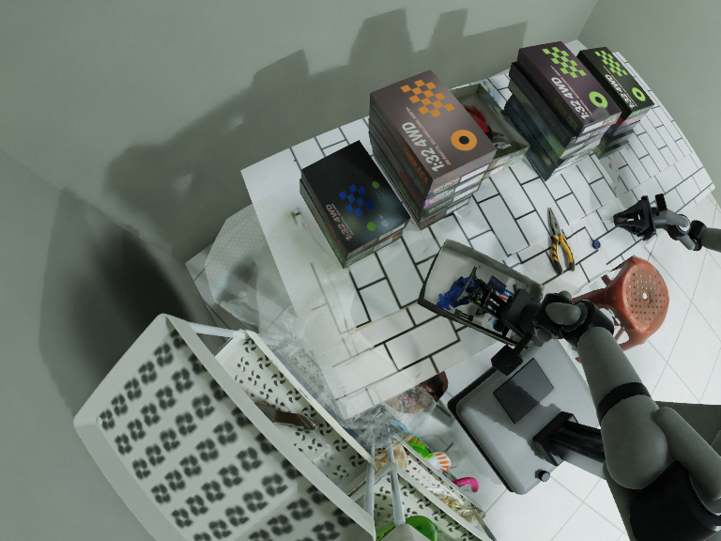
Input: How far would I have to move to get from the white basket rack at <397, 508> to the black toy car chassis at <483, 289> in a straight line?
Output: 0.448 m.
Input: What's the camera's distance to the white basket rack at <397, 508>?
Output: 0.358 m.
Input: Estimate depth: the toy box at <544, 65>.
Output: 0.560 m.
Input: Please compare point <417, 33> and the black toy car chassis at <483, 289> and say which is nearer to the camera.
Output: The black toy car chassis at <483, 289>.
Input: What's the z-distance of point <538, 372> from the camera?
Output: 1.121 m.
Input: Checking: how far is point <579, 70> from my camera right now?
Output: 0.557 m.
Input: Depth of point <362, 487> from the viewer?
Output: 0.542 m.
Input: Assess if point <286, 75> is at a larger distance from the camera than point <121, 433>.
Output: Yes.
